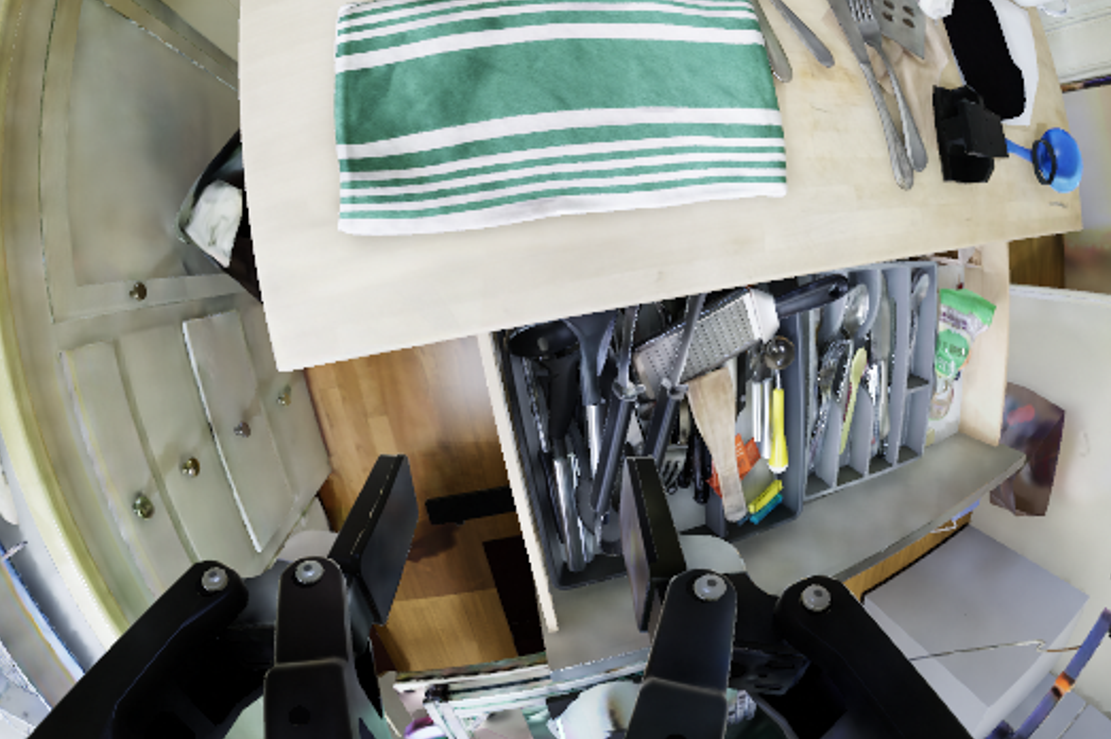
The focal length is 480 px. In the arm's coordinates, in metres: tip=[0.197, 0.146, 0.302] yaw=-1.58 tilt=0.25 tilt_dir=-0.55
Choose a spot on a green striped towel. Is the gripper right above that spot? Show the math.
Green striped towel: pixel (538, 143)
Spot straight below the gripper: (496, 321)
Gap right in the picture ≈ 0.026 m
Gap up in the picture ≈ 0.134 m
Picture right, in the arm's axes = (cos(yaw), sin(yaw)) = (cos(-1.58), sin(-1.58)) = (-0.009, -1.000)
Picture up, in the arm's axes = (-sin(yaw), cos(yaw)) = (1.000, -0.009)
Move = gap right × picture right + gap up × picture up = 0.026 × (-0.009, -1.000) + 0.134 × (1.000, -0.009) = (0.134, -0.027) m
Target = tip + move = (0.197, 0.146) + (0.134, -0.027) = (0.331, 0.119) m
Length of the move = √(0.134² + (-0.027)²) = 0.137 m
Lined up (within 0.02 m)? 0.137 ≥ 0.02, so no
